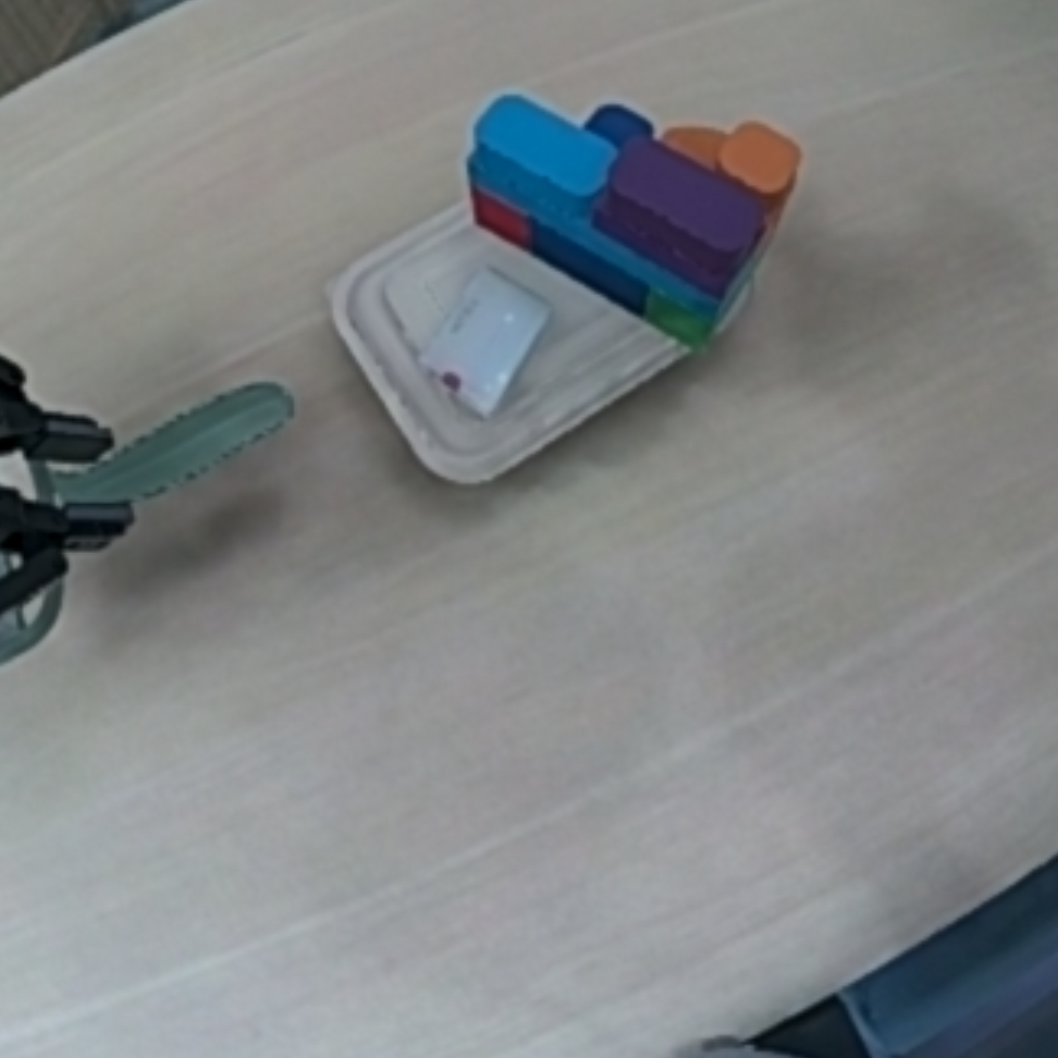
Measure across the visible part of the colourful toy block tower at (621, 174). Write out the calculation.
Actual size ≈ 13.0 cm
Opposite edges: (495, 101), (763, 257)
Size in the image = sqrt((763 - 495)^2 + (257 - 101)^2) = 310 px
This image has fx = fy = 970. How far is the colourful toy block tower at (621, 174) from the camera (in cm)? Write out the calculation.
Distance from the camera = focal length * actual size / size in the image = 970 * 13.0 / 310 = 40.7 cm
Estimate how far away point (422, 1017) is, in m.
0.427
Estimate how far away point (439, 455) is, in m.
0.436
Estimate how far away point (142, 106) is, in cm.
51.2
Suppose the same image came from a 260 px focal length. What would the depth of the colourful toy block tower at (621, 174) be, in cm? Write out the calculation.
Distance from the camera = focal length * actual size / size in the image = 260 * 13.0 / 310 = 10.9 cm
